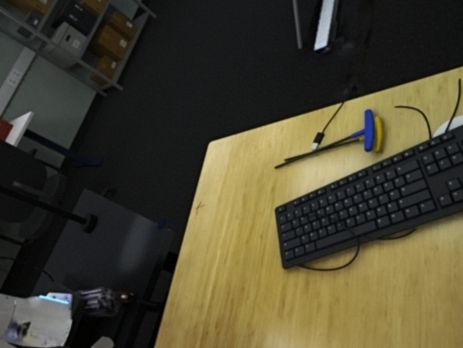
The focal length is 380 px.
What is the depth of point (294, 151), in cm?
85.6
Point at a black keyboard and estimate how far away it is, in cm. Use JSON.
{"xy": [429, 190], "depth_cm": 58.9}
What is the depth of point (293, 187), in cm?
81.1
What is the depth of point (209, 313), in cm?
81.9
